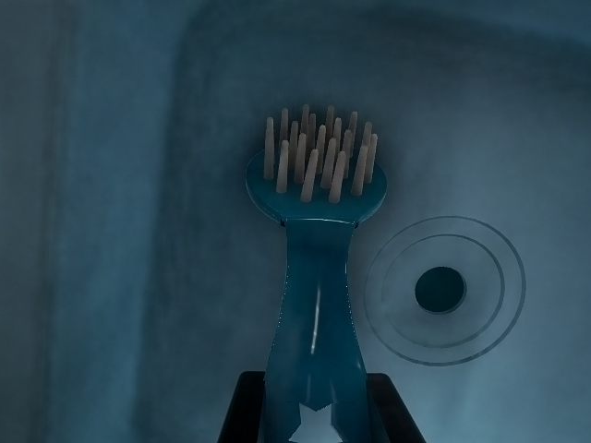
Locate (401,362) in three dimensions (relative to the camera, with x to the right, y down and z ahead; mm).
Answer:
(40, 53, 137)

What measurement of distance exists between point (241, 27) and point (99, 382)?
110 mm

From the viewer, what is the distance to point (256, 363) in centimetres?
13.7

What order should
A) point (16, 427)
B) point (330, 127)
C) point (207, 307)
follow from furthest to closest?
1. point (207, 307)
2. point (330, 127)
3. point (16, 427)

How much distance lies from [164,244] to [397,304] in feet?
0.281

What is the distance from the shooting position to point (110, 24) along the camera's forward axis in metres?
0.069

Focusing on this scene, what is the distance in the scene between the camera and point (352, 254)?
129 mm

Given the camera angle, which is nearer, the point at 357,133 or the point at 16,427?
the point at 16,427

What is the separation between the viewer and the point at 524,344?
0.135 meters

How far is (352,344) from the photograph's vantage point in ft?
0.297

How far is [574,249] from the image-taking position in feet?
0.417

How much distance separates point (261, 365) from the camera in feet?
0.450

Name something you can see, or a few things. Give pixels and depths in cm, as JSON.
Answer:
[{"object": "blue utensil", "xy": [298, 193], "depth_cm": 9.4}]

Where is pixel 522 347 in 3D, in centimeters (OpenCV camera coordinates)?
(8.4, 4.6, 13.5)

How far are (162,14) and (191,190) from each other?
52 millimetres

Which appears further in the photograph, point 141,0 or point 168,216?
point 168,216

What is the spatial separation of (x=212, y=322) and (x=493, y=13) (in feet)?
0.419

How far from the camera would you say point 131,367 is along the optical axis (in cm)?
12.1
